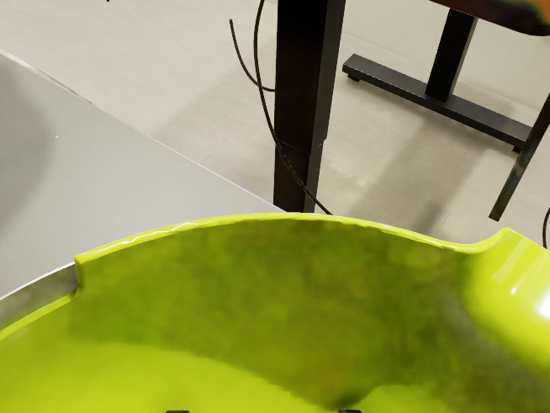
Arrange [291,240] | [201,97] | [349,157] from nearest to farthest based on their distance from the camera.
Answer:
[291,240] → [349,157] → [201,97]

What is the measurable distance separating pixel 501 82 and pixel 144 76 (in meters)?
1.076

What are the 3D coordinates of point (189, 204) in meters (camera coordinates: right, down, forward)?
(-0.039, -0.001, 0.245)

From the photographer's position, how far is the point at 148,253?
125 millimetres

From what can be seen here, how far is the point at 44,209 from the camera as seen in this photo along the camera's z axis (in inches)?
9.49

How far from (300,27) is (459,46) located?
821 mm

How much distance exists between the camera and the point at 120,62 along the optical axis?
1669mm

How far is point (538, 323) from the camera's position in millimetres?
130

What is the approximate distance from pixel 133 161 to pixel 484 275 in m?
0.181

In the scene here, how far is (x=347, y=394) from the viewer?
16.1 centimetres

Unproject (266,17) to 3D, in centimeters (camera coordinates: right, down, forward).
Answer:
(-3.1, -63.5, 183.3)

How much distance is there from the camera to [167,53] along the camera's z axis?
1.702m

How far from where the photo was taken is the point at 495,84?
1640mm

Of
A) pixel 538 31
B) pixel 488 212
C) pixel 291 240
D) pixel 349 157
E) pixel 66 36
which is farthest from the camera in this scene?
pixel 66 36

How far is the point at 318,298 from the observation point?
0.486ft

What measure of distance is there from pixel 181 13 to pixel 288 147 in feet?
3.913

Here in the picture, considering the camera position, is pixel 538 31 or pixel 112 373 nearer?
pixel 112 373

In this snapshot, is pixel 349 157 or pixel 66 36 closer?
pixel 349 157

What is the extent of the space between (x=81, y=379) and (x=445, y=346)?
9.8 centimetres

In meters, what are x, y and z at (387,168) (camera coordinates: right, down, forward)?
(0.293, -0.098, 1.421)

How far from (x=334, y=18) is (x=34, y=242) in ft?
1.725

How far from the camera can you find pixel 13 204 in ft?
0.794

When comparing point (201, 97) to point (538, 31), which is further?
point (201, 97)
